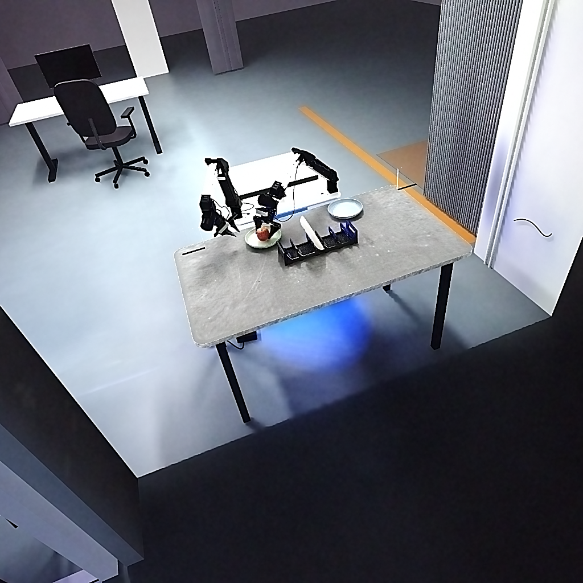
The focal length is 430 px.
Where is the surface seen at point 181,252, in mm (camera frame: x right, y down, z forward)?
(-596, -212, 2334)

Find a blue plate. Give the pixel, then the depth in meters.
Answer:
(353, 208), 2.439 meters

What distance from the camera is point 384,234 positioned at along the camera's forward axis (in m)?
2.224

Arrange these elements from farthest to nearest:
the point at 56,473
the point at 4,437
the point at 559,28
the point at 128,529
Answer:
the point at 559,28
the point at 128,529
the point at 56,473
the point at 4,437

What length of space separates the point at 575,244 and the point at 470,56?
1.383 meters

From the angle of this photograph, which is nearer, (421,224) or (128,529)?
(128,529)

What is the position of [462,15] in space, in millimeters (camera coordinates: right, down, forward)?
(1076, -1744, 2709)

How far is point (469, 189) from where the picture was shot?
318.5 centimetres

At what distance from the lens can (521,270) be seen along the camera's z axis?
276.9 centimetres

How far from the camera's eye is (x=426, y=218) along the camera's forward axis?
228.3 centimetres

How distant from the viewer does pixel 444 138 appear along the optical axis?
3.270 metres

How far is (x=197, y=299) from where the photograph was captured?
2027 millimetres

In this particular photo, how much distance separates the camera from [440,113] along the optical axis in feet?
10.568

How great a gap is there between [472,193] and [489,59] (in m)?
0.894

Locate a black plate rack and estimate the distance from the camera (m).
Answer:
(333, 238), 2.235 m

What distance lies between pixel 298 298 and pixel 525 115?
5.369 feet

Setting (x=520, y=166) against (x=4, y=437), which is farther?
(x=520, y=166)

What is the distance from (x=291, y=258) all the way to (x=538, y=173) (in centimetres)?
148.5

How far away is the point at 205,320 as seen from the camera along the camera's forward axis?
1.910 meters
